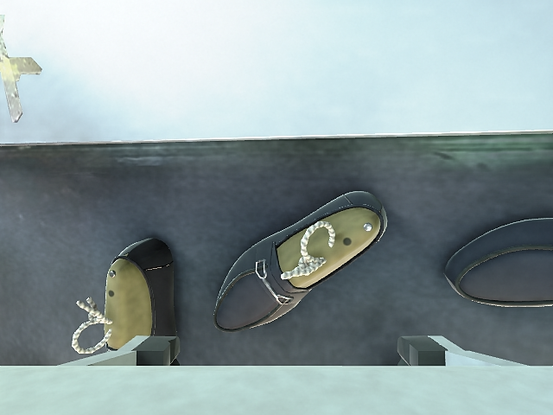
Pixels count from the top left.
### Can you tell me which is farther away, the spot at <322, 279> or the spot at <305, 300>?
I'd go with the spot at <305, 300>.

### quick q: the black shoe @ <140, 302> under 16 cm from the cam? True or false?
false

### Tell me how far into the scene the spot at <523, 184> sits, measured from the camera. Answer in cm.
It's about 32.9 cm away.

